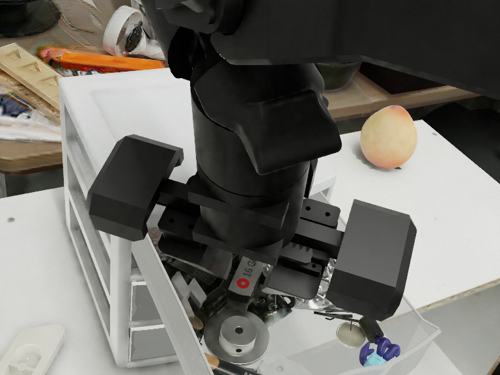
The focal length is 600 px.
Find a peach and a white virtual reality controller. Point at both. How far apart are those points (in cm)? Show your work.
Peach: at (386, 129), depth ≈ 76.2 cm
White virtual reality controller: at (128, 45), depth ≈ 108.0 cm
Gap in the image plane ≈ 43.1 cm
Depth gap = 108.0 - 76.2 = 31.8 cm
Distance = √(gap in the image plane² + depth gap²) = √(43.1² + 31.8²) = 53.6 cm
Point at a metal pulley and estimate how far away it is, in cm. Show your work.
Location: (243, 336)
Opposite edges: (205, 324), (268, 347)
Size in the image = √((268 - 205)² + (347 - 324)²) = 67 px
True size ≈ 4.6 cm
Depth = focal length × true size / size in the image = 600 × 4.6 / 67 = 41.2 cm
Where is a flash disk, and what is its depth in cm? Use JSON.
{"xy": [237, 290], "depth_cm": 42.7}
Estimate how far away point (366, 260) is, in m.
0.324
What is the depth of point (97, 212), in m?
0.344
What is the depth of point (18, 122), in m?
0.887
